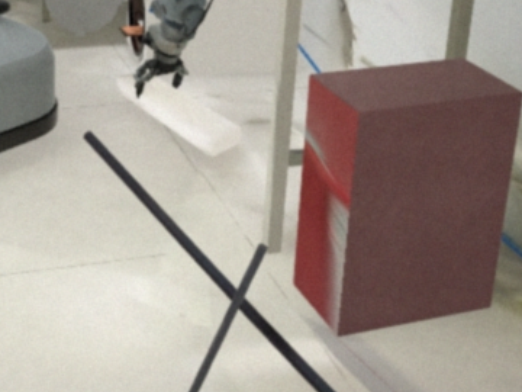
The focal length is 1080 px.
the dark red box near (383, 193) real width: 35 cm
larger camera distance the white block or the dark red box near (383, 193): the white block
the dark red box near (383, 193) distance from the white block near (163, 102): 89 cm
